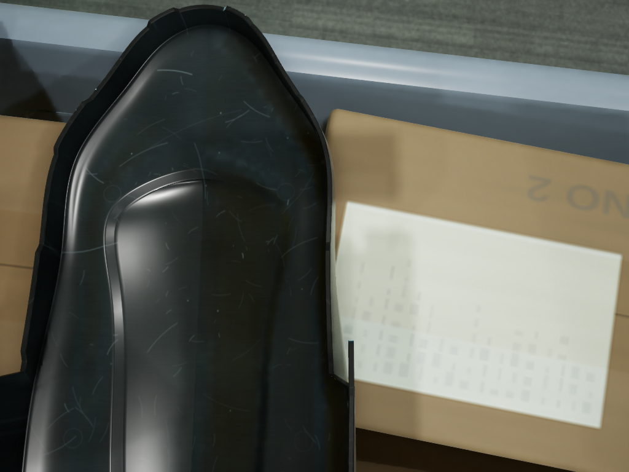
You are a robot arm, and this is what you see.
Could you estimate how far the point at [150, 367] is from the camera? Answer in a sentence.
The photo places the point at [150, 367] at a depth of 0.250 m.
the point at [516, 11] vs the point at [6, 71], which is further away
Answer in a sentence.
Of the two, the point at [516, 11] and the point at [6, 71], the farther is the point at [516, 11].
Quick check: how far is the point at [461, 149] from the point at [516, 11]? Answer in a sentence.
The 3D distance between the point at [461, 149] and the point at [516, 11] comes to 0.689 m.
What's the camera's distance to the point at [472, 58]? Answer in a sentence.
The depth at the point at [472, 58] is 0.293 m.
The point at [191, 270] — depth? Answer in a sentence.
The z-distance from the camera to the point at [191, 270] is 0.260 m.
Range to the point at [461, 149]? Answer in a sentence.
The camera's distance to the point at [461, 149] comes out to 0.271 m.
